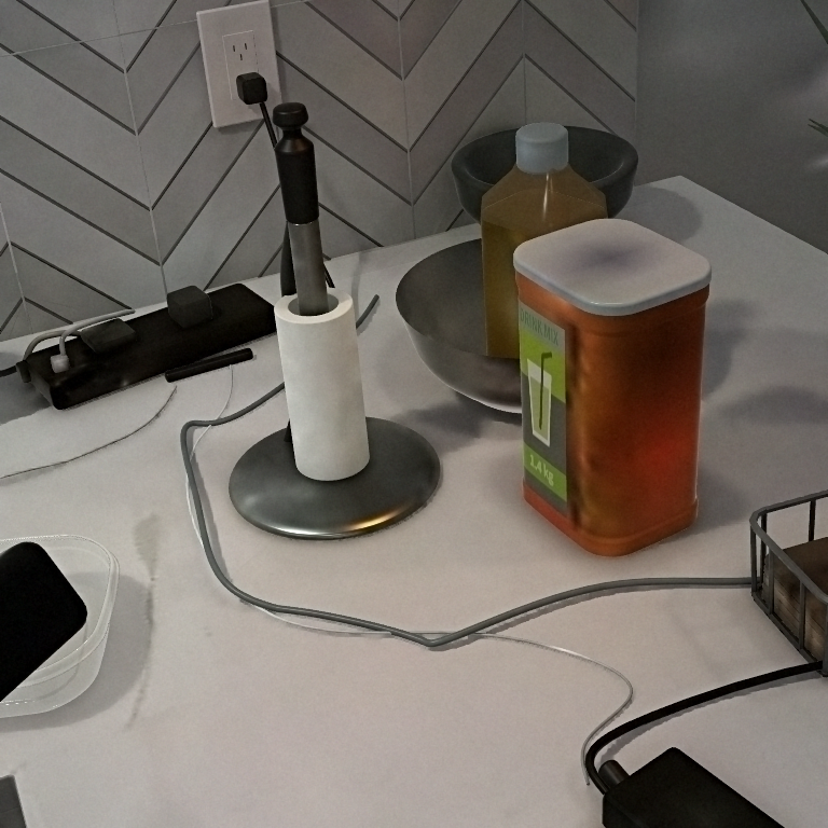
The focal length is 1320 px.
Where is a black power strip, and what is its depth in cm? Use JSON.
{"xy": [140, 353], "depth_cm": 129.7}
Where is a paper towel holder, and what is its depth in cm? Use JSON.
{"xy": [323, 478], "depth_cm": 110.3}
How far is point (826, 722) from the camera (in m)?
0.859
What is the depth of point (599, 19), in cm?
151.4
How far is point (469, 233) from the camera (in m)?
1.557
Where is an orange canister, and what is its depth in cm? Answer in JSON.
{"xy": [634, 436], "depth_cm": 96.7}
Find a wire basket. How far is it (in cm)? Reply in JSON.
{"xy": [756, 515], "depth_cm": 93.7}
